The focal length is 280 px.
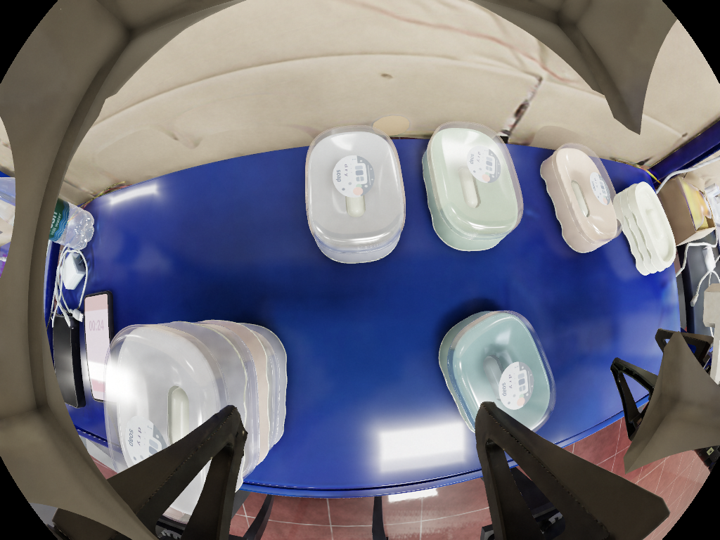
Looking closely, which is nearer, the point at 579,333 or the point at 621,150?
the point at 579,333

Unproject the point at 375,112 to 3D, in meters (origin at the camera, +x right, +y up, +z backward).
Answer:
(0.018, 0.183, -0.290)

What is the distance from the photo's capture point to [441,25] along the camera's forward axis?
0.513ft

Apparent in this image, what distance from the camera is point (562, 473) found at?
0.138ft

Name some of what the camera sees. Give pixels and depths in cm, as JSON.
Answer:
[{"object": "black rectangular slab", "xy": [65, 344], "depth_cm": 24.0}, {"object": "wavy-edged oval trays", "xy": [654, 226], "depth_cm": 24.1}]

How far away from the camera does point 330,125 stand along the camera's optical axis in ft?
0.991

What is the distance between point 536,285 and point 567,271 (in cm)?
5.7

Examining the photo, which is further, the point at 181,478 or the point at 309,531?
the point at 309,531

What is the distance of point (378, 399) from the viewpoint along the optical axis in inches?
9.95

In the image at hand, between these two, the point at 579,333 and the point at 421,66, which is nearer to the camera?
the point at 421,66

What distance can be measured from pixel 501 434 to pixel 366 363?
19.8cm

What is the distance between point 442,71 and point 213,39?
0.205 m

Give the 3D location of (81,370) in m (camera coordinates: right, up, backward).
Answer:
(-0.422, -0.152, -0.252)

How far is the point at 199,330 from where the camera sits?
0.507 ft

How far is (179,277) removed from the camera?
0.910ft

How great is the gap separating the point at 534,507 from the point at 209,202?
1.945 ft

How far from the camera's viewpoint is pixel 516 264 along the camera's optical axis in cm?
27.7

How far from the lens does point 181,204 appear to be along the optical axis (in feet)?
0.967
